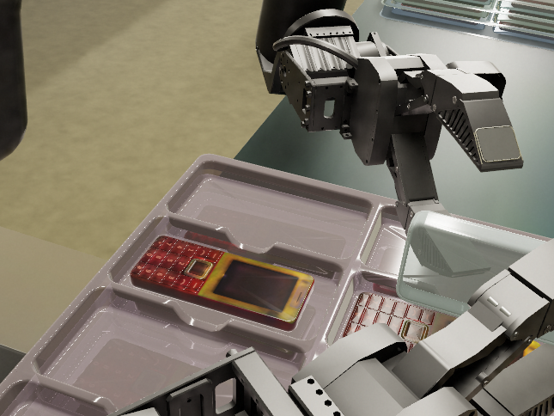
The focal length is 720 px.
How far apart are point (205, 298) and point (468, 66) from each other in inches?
11.38

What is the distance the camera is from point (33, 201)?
199.7 centimetres

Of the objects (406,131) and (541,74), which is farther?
(541,74)

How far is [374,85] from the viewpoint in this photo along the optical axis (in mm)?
526

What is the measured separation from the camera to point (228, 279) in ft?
1.79

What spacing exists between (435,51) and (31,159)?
4.748 ft

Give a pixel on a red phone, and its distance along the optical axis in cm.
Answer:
(233, 296), 53.1 cm

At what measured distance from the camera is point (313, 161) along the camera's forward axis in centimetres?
83.2

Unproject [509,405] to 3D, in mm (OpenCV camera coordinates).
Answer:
(119, 100, 368)

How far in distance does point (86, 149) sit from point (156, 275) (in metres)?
1.77

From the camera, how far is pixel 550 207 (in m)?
0.79

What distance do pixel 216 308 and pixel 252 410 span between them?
21.8 cm

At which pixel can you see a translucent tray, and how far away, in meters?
[386, 1], 1.192 meters

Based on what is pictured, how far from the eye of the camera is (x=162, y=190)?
207.8 cm

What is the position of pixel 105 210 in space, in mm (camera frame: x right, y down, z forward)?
(-474, 6, 1986)

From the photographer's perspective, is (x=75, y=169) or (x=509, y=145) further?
(x=75, y=169)

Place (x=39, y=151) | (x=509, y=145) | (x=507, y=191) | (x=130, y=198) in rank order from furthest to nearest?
(x=39, y=151) → (x=130, y=198) → (x=507, y=191) → (x=509, y=145)

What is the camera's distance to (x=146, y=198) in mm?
2040

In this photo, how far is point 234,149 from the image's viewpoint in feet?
7.48
